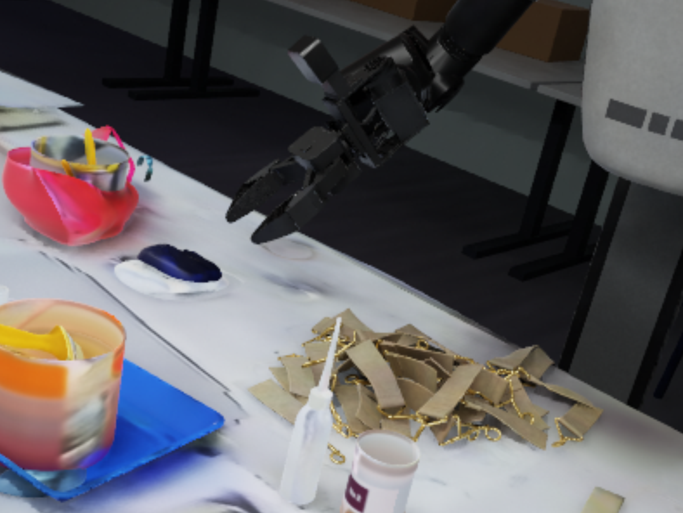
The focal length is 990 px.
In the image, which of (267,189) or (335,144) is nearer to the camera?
(335,144)

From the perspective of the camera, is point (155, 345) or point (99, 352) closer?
point (99, 352)

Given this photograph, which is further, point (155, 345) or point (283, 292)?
point (283, 292)

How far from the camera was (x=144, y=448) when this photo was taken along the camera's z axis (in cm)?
99.1

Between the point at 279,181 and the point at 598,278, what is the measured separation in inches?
23.49

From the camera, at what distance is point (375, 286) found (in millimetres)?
1520

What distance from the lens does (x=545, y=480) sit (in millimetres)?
1084

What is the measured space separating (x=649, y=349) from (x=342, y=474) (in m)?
0.722

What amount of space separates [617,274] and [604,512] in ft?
1.909

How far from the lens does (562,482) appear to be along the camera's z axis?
1088 mm

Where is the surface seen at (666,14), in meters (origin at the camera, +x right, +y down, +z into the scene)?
(0.385, -0.286, 1.190)

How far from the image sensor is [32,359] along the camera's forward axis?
2.840 ft

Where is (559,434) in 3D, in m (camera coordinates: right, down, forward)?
(0.263, 0.214, 1.181)

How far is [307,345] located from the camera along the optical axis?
1.267m

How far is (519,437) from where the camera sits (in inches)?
45.87

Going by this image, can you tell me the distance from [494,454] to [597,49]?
1.742 ft

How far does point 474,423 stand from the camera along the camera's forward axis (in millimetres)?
1175
